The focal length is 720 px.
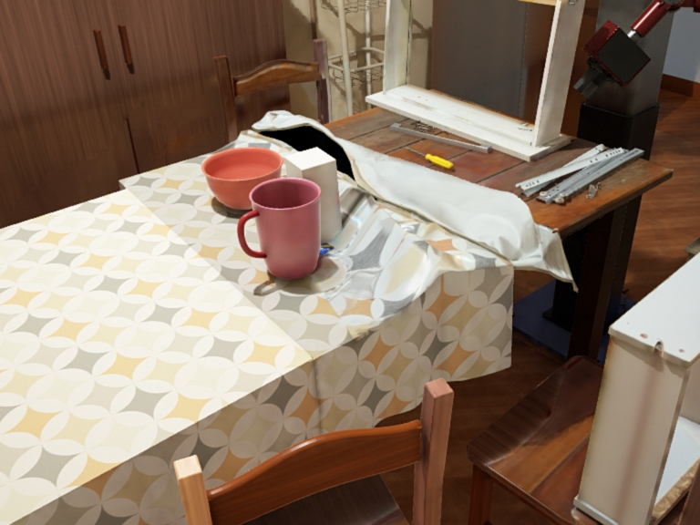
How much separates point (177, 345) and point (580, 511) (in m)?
0.739

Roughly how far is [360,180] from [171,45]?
1127mm

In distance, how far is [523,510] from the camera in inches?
71.05

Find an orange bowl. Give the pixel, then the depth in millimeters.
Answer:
[224, 177], 1588 millimeters

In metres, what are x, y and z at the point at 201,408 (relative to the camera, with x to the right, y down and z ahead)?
(-0.211, 0.208, 1.018)

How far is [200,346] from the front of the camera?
3.733 ft

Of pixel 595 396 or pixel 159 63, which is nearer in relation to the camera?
pixel 595 396

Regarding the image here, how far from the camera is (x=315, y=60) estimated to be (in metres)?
2.271

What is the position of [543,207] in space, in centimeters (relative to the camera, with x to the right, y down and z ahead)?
(40.5, -11.5, 149.5)

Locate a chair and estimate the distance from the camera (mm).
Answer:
(264, 74), 2188 mm

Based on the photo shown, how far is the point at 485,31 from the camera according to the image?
3212 mm

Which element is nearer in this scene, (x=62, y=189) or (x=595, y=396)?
(x=595, y=396)

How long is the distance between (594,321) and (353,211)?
78.6 centimetres

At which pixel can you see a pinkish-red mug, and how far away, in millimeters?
(300,227), 1223 millimeters

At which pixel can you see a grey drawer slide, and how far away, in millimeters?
(620, 159), 1655 millimeters

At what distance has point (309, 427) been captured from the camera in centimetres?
116.2

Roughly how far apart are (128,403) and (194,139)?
1.660 metres

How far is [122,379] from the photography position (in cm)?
107.7

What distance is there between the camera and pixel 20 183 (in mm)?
2216

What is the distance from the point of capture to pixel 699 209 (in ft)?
10.137

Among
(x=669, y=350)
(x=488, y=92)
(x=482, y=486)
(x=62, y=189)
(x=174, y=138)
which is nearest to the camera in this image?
(x=669, y=350)

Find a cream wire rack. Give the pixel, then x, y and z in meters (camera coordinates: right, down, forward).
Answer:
(346,63), at (-0.014, -0.857, 3.078)
